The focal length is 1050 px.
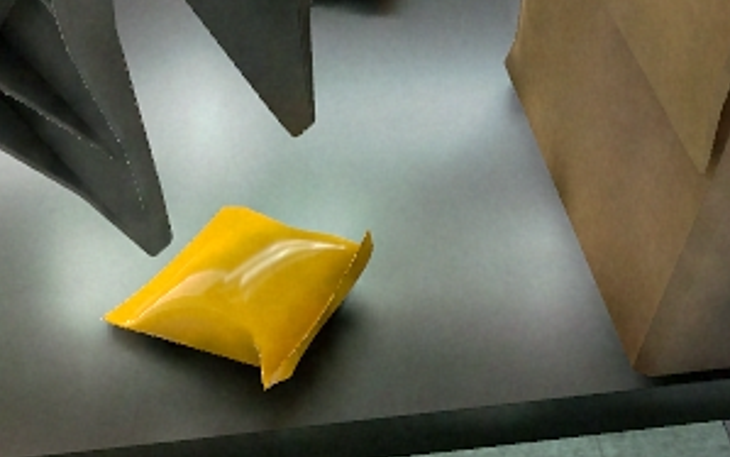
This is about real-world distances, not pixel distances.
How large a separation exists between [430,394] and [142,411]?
0.096m

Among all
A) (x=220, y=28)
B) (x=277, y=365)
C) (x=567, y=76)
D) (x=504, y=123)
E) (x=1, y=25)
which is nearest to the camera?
(x=1, y=25)

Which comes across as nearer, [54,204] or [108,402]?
[108,402]

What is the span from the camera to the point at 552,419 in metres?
0.356

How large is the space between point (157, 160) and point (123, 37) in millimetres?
94

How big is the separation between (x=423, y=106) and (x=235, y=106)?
0.270ft

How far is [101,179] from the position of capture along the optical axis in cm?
30.1

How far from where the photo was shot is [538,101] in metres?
0.432

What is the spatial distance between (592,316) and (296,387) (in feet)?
0.355

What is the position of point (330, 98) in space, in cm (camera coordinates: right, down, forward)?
(-1.5, -5.7, 46.4)

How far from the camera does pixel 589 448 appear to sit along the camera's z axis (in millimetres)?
1104

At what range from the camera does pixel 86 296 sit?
14.88 inches

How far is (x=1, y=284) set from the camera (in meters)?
0.382

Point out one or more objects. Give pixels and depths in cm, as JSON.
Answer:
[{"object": "yellow packet", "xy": [255, 260], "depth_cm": 35.5}]

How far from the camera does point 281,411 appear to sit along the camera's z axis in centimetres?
34.2

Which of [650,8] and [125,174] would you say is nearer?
[125,174]

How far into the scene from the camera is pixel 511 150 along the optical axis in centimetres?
43.9

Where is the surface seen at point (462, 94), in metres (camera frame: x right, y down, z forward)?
(0.043, -0.059, 0.467)
